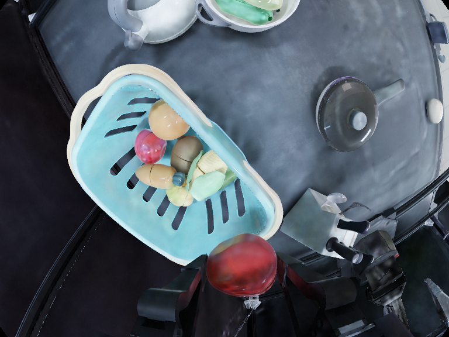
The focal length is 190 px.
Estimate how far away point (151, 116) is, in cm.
22.9
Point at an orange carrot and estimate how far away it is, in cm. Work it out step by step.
Location: (163, 171)
Opposite edges: (157, 187), (162, 164)
Size in the image = sqrt((162 - 157)^2 + (187 - 164)^2) = 24 px
Real size: about 3.4 cm
Depth = focal length * real size / size in the image = 190 * 3.4 / 24 = 26.9 cm
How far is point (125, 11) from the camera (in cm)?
12.4
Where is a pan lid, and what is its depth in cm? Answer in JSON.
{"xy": [359, 104], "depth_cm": 21.4}
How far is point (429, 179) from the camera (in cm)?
31.6
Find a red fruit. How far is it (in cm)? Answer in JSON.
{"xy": [236, 268], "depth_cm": 11.4}
